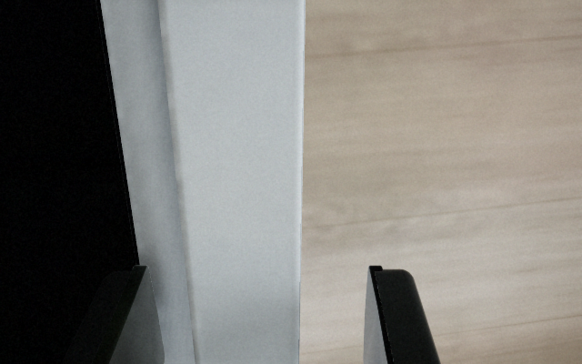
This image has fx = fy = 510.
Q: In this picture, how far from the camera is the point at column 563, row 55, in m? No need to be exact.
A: around 0.48m
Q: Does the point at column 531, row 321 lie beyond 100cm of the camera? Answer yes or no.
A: no
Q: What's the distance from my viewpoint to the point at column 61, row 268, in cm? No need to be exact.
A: around 20cm
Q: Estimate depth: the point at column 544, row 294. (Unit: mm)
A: around 620mm
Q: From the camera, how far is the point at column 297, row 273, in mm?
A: around 72mm
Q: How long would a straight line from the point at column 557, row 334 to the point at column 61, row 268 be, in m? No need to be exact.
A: around 0.65m
